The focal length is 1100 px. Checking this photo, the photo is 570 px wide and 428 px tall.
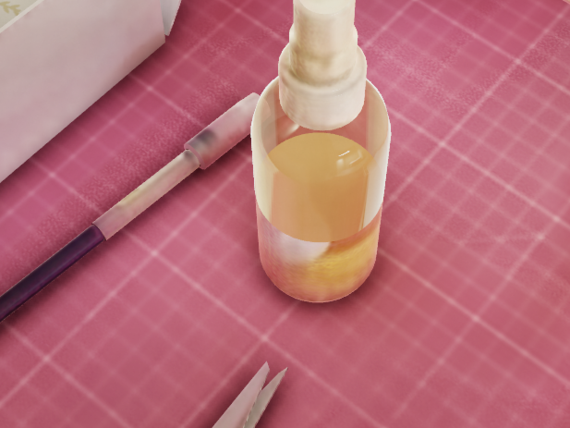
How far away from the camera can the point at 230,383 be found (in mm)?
359

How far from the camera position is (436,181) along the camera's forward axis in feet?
1.301

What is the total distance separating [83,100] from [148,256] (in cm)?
6.6

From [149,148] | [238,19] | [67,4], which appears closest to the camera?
[67,4]

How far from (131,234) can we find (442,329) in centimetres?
11.3

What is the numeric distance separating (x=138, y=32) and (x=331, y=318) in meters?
0.128

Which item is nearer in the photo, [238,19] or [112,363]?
[112,363]

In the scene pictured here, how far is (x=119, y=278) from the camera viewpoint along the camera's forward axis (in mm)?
379

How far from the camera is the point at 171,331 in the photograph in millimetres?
368

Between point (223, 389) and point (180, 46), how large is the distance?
5.64 inches

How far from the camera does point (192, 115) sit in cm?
41.3

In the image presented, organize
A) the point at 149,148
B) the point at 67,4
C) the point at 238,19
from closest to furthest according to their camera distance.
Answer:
1. the point at 67,4
2. the point at 149,148
3. the point at 238,19

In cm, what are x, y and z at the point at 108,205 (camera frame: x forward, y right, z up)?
(39.3, -6.3, 0.3)

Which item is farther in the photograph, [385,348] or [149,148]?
[149,148]

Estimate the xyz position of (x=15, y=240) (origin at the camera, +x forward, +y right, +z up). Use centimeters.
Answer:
(38.7, -9.4, -0.9)

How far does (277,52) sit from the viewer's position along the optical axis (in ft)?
1.403

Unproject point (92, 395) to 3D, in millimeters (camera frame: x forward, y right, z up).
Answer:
(357, -62, -58)

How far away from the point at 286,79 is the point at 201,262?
11.1cm

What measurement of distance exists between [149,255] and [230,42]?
3.84 inches

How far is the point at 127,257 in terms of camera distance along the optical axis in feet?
1.255

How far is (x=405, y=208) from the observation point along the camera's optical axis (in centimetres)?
39.1

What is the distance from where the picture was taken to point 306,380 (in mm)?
359
